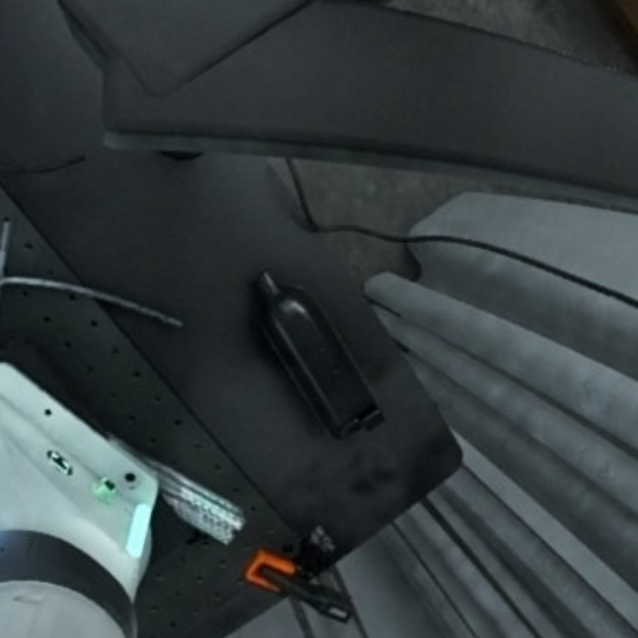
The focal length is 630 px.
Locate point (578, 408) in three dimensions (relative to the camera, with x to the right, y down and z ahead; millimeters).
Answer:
(318, 102, 723)

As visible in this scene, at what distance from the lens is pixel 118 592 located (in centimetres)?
33.8

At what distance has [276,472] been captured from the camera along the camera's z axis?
20.62 inches

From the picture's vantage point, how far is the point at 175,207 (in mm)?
462

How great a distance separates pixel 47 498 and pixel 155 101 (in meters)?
0.348

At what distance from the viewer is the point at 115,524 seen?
0.387 m

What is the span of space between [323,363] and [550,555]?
1.247 ft

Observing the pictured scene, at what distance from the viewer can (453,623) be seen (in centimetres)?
76.1

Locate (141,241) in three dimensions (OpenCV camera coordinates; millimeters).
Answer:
(-132, -59, 459)

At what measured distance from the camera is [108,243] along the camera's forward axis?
0.453 metres

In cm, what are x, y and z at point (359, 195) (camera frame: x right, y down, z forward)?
(9.4, -27.2, 138.0)

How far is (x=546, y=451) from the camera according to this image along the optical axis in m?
0.784

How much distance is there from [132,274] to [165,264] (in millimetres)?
26

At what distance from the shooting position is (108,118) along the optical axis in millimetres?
65

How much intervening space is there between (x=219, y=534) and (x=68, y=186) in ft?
0.969

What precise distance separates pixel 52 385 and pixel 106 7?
39.8 cm

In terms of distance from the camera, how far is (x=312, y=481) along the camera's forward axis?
53.4 cm

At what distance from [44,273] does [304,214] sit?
7.99 inches
